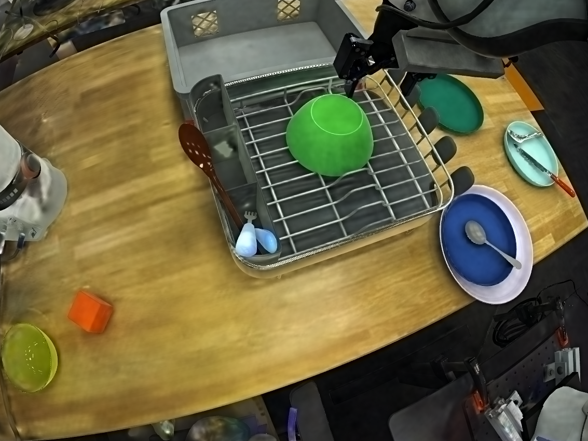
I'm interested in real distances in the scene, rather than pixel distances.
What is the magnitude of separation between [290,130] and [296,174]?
7.5 cm

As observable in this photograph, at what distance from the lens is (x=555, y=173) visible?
65.6cm

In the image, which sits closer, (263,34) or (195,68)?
(195,68)

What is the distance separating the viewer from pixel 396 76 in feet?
1.854

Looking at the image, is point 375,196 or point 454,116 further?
point 454,116

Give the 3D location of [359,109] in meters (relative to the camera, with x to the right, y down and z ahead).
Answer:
(0.108, -0.183, 0.513)

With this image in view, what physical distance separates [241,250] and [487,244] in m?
0.483

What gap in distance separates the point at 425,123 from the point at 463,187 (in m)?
0.132

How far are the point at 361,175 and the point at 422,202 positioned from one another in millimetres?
126

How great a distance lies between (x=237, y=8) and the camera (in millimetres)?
646

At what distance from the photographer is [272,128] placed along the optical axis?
0.583 m

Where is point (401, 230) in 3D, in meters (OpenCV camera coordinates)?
(0.166, 0.014, 0.487)

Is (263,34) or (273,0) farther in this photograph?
(263,34)

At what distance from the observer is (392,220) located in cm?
50.6

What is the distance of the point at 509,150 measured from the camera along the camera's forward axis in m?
0.675

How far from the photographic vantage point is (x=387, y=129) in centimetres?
59.0

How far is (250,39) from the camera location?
0.713 m
